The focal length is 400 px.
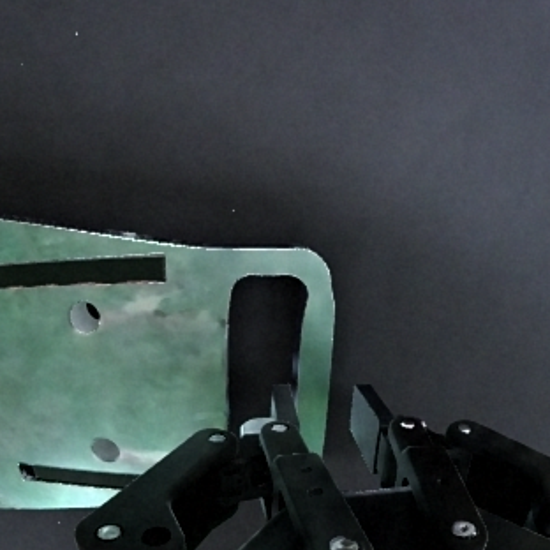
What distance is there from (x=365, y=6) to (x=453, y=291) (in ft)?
0.498

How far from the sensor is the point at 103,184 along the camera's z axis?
0.173 m

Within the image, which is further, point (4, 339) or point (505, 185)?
point (505, 185)

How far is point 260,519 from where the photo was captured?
0.213 meters

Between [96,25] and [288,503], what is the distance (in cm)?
21.2

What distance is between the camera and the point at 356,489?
0.700 ft

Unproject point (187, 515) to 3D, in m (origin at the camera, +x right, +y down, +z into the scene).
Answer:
(-0.022, 0.060, 0.087)

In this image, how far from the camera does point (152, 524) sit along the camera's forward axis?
0.223 feet

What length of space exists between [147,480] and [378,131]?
17.1cm

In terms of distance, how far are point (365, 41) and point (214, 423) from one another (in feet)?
0.648

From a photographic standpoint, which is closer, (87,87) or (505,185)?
(87,87)

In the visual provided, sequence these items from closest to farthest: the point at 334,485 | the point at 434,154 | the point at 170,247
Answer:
the point at 334,485 < the point at 170,247 < the point at 434,154

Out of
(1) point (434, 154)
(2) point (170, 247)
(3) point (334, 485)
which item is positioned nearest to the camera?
(3) point (334, 485)

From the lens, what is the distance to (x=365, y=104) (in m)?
0.176

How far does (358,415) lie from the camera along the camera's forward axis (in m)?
0.151

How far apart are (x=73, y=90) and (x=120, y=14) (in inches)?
1.76

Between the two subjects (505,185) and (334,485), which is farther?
(505,185)

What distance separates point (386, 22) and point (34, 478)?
30.9 cm

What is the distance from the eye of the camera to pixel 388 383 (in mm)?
202

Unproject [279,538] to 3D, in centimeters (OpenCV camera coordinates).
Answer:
(0.2, 5.4, 7.0)

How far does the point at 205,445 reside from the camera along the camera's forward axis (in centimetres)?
10.2

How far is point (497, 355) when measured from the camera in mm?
204

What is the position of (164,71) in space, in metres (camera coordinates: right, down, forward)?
(-0.049, -0.096, 0.167)
